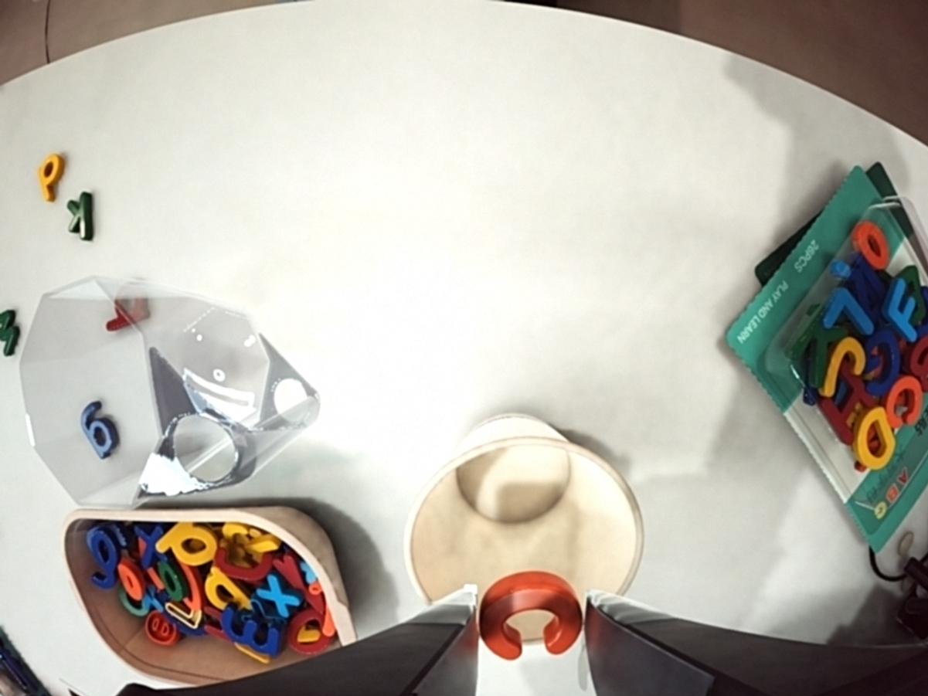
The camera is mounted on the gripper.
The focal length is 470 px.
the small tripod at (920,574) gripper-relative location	Right by 29 cm, down by 9 cm and forward by 10 cm.
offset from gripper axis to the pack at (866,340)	Right by 17 cm and up by 7 cm.
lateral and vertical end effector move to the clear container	Left by 11 cm and up by 5 cm.
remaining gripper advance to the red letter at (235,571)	9 cm.
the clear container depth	13 cm.
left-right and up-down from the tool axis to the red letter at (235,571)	Left by 13 cm and down by 5 cm.
